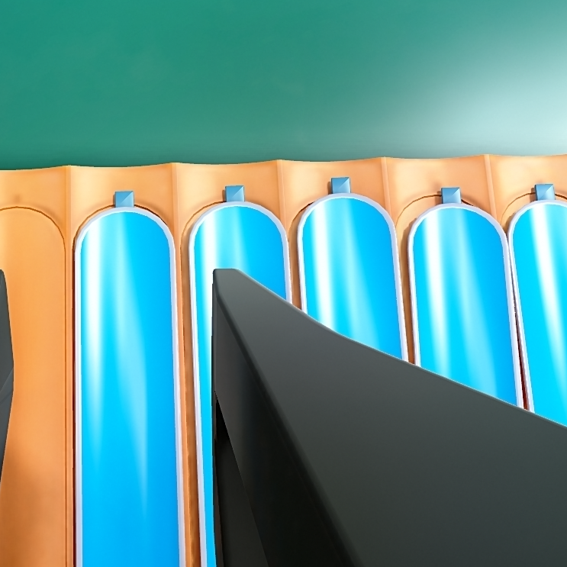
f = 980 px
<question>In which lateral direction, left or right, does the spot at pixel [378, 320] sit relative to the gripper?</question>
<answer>The answer is right.</answer>
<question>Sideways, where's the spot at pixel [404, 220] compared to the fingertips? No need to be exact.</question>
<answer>Close to 4 cm to the right.</answer>
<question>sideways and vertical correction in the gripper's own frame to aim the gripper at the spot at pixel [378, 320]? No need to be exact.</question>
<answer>Move the gripper 4 cm to the right and 2 cm down.</answer>
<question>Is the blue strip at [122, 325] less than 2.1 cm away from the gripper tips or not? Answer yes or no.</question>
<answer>no</answer>
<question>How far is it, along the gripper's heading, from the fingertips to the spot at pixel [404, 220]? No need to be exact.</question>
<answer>Approx. 4 cm.</answer>
